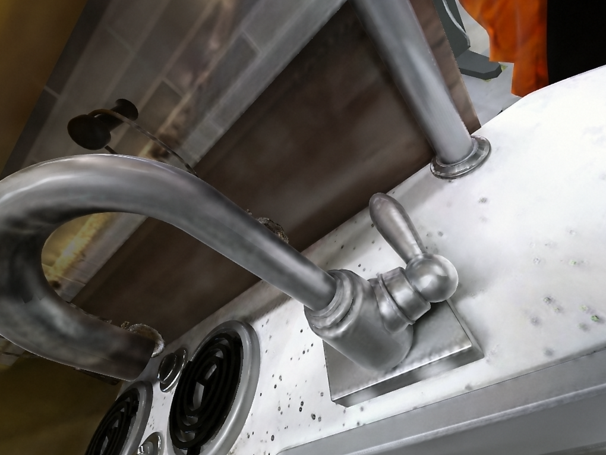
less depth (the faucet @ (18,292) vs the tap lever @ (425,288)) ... the faucet
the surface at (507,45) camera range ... 0.390m
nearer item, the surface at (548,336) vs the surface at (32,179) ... the surface at (32,179)
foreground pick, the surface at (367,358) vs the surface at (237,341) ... the surface at (367,358)
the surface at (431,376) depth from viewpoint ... 0.141m
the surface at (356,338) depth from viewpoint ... 0.122m
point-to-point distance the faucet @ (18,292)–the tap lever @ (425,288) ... 0.161m
